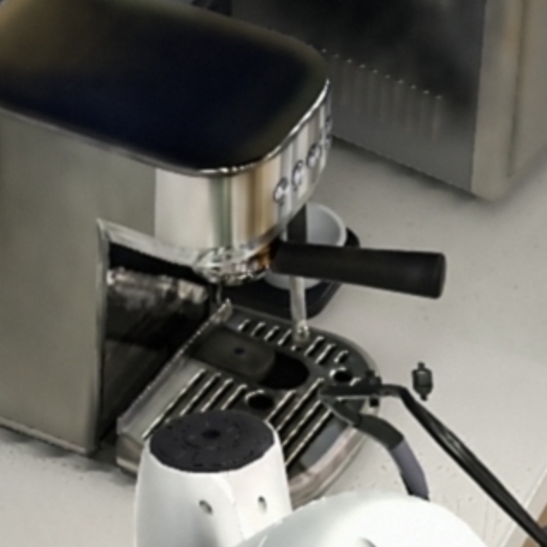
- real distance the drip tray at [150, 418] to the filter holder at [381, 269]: 0.2 m.
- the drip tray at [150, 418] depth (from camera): 2.3 m.
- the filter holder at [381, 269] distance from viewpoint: 2.2 m.
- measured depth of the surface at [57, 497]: 2.3 m.
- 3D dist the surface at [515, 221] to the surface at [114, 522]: 0.5 m.
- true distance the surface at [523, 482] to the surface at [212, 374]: 0.2 m.
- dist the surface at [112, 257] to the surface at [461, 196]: 0.5 m.
